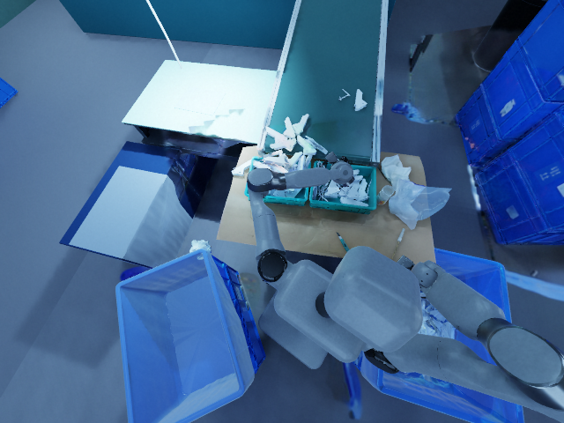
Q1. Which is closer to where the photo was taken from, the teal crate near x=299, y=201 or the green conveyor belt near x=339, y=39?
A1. That's the teal crate.

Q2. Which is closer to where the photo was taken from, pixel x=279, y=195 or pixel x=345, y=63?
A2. That's pixel x=279, y=195.

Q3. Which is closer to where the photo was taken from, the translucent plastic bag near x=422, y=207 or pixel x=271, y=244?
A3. That's pixel x=271, y=244.

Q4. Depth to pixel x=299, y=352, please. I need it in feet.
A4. It's 4.6 feet away.

